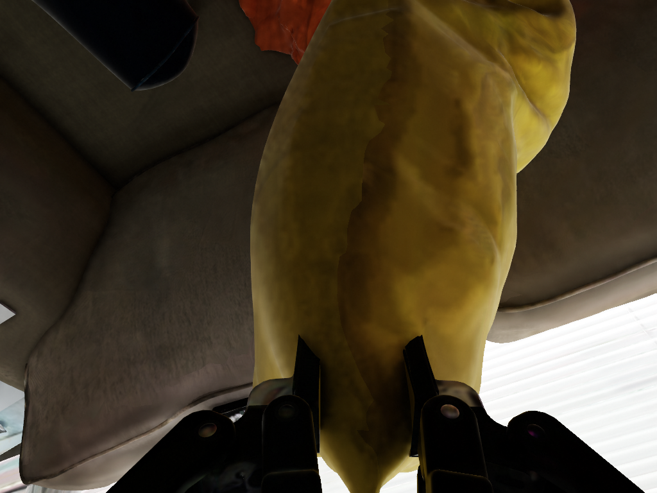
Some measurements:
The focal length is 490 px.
Input: Tell me if point (436, 74) is farther away than point (384, 196). Format: JSON
Output: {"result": true}
Input: Find the depth of point (605, 113). Answer in millimetres. Format: JSON
Output: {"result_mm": 558}
Input: What's the spatial distance between point (605, 113) and point (384, 196), in millimetres? Format: JSON
Output: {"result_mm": 504}
Input: Camera distance of point (580, 85), in millimetres? Format: JSON
Output: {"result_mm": 582}
Input: Give me the depth of point (512, 141). Answer in millimetres. Format: JSON
Output: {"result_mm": 240}
Input: What distance is there between point (512, 141) and point (436, 74), in millimetres? Format: JSON
Output: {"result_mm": 54}
Input: Distance of point (78, 312) from the lens, in millimetres? Format: JSON
Output: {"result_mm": 770}
